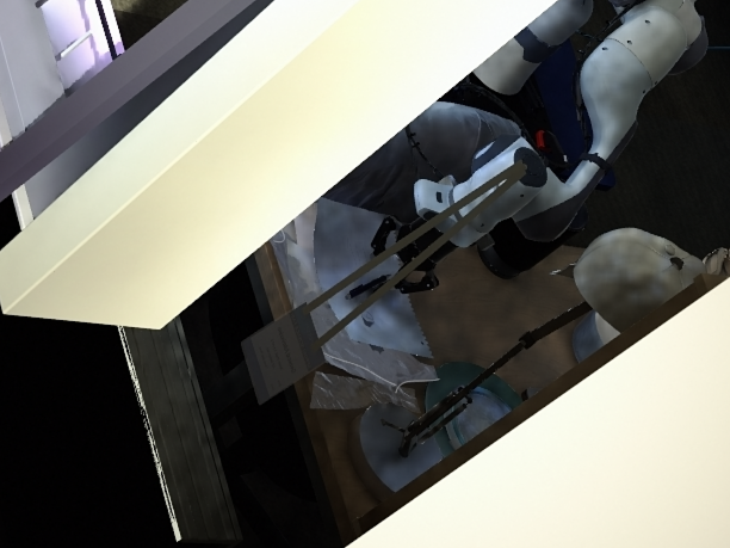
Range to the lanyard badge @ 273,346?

13.6 feet

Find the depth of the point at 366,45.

12.2 feet

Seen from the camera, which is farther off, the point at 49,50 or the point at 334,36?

the point at 49,50

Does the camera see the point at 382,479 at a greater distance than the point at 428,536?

yes

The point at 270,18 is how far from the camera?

12.3 feet

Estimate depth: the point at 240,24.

12.5 feet

